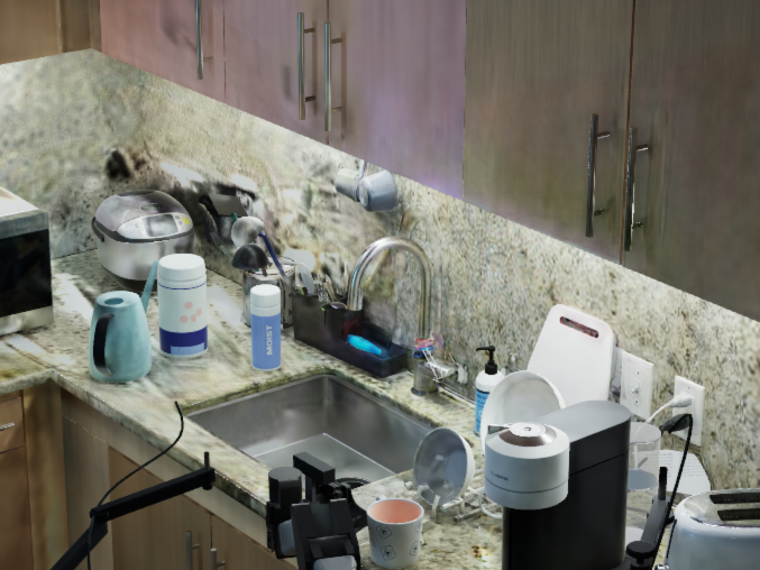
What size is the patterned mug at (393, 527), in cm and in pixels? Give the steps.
True size: about 12.8 cm
Opposite edges: (388, 567), (397, 498)
Apparent size = sqrt((397 - 388)^2 + (567 - 498)^2) = 70 px
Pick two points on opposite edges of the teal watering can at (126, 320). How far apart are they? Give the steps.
True size: about 11.3 cm
Opposite edges: (92, 318), (146, 322)
Apparent size = sqrt((146 - 92)^2 + (322 - 318)^2) = 54 px
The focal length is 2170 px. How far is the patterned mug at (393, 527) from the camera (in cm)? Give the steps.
Distance from the camera = focal length * true size / apparent size = 2170 * 12.8 / 70 = 396.8 cm
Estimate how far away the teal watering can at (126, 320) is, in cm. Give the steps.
Distance from the camera = focal length * true size / apparent size = 2170 * 11.3 / 54 = 454.1 cm
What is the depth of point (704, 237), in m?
3.370
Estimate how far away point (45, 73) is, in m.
5.016
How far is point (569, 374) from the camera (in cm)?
411.4
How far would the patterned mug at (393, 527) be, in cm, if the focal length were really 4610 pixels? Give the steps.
Distance from the camera = focal length * true size / apparent size = 4610 * 12.8 / 70 = 843.0 cm
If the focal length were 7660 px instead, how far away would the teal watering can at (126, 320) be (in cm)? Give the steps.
Distance from the camera = focal length * true size / apparent size = 7660 * 11.3 / 54 = 1602.9 cm
